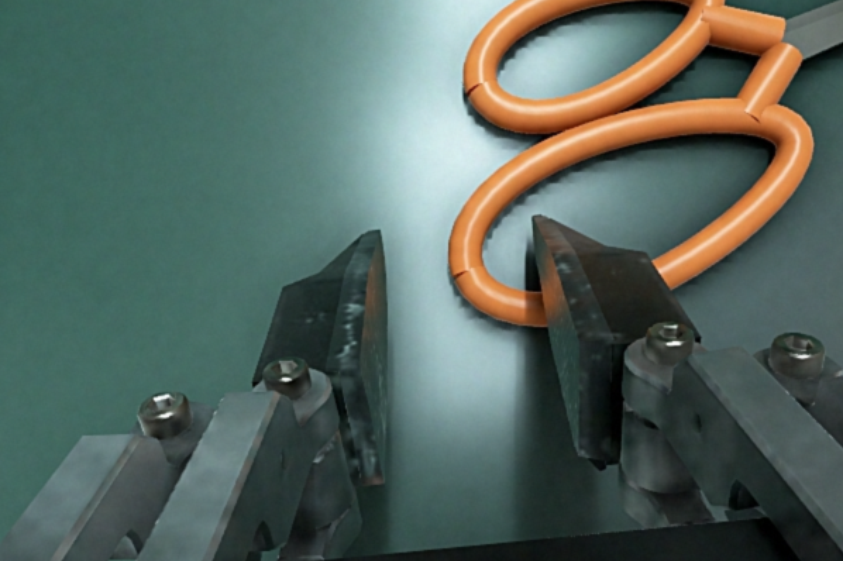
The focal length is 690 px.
measured fingertip distance to the spot at pixel x=17, y=229	95 mm
measured fingertip distance to the spot at pixel x=456, y=178	15 mm
measured fingertip distance to the spot at pixel x=117, y=206	74 mm
